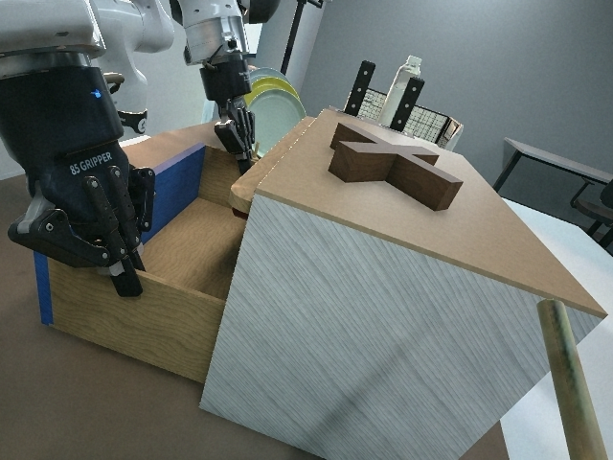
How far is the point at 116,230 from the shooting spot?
258 mm

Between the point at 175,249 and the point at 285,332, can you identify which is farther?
the point at 175,249

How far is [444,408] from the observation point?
0.898ft

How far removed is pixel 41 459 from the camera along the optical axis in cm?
25.6

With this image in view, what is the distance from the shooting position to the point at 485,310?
228 millimetres

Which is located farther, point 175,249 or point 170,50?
point 170,50

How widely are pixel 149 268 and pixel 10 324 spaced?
0.150 meters

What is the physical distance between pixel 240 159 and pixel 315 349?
0.399 metres

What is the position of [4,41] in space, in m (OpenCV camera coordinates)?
(-0.140, -0.088, 0.150)

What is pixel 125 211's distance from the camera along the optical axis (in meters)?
0.264

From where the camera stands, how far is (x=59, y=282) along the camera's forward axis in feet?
0.980

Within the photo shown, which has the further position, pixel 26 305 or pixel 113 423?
pixel 26 305

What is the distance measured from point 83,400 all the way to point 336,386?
0.758ft

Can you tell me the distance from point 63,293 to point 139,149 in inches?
21.73

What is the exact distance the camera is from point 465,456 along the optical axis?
0.380 meters

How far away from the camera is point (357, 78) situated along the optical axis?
1.753 feet

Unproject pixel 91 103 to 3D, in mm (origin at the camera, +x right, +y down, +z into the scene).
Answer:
(-140, -82, 213)
